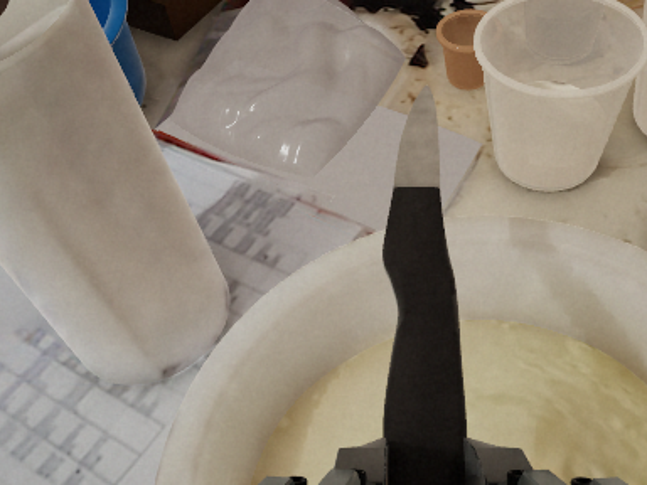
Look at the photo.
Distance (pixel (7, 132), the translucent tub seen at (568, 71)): 391 mm
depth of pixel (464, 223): 361 mm
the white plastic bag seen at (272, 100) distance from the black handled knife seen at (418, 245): 334 mm
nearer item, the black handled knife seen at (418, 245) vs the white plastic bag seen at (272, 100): the black handled knife
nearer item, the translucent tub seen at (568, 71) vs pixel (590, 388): pixel (590, 388)
